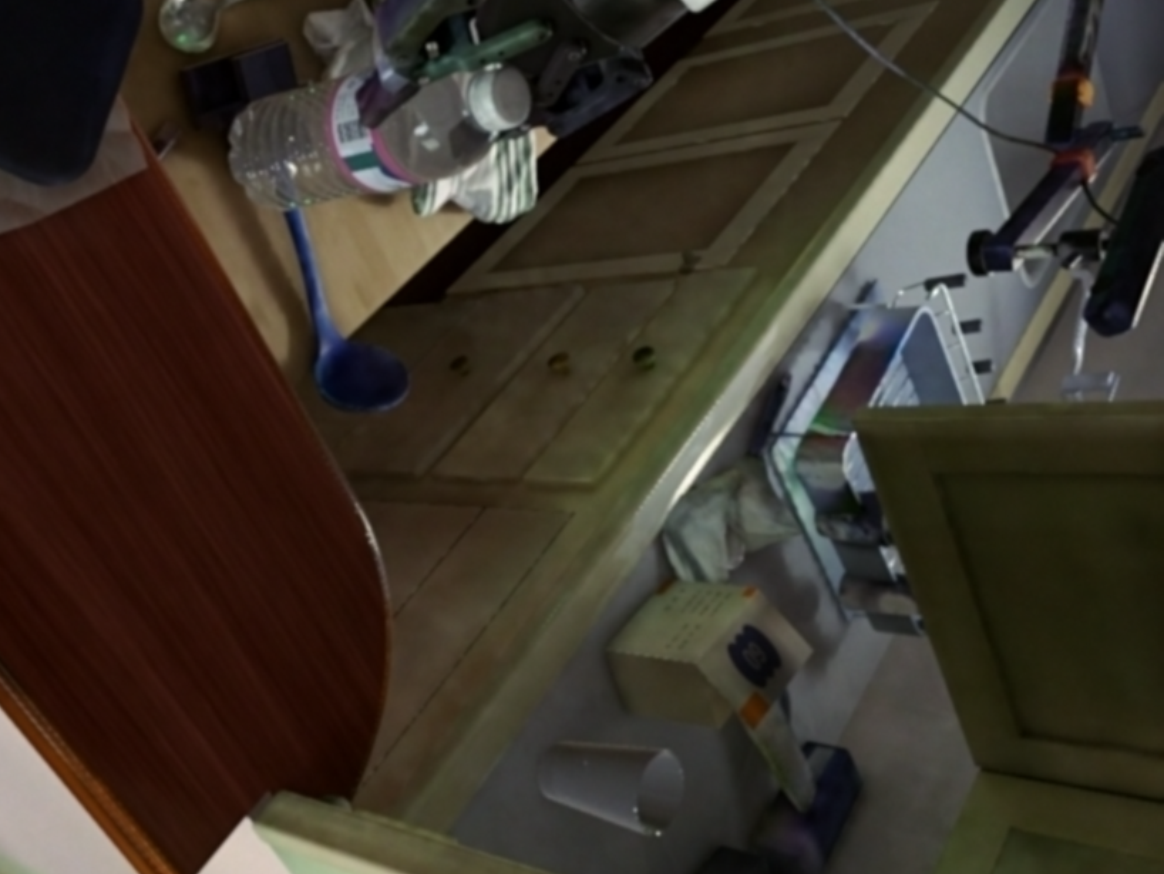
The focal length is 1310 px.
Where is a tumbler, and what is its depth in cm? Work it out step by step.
Position in the image: (651, 803)
Edge pixels: (545, 754), (681, 800)
Size in the image = sqrt((681 - 545)^2 + (800 - 754)^2) = 144 px
Actual size: about 14.0 cm
Depth = focal length * actual size / size in the image = 1310 * 14.0 / 144 = 127.4 cm
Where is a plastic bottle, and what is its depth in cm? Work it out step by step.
Position in the image: (295, 128)
Edge pixels: (349, 72), (373, 192)
Size in the image = sqrt((373 - 349)^2 + (192 - 72)^2) = 122 px
Actual size: about 6.1 cm
Depth = focal length * actual size / size in the image = 1310 * 6.1 / 122 = 65.5 cm
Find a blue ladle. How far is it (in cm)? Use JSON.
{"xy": [377, 379], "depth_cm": 110.6}
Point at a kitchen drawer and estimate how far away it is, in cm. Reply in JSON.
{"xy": [512, 336], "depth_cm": 196.7}
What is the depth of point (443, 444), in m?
1.80
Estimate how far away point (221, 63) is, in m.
0.99
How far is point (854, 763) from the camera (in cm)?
164.7
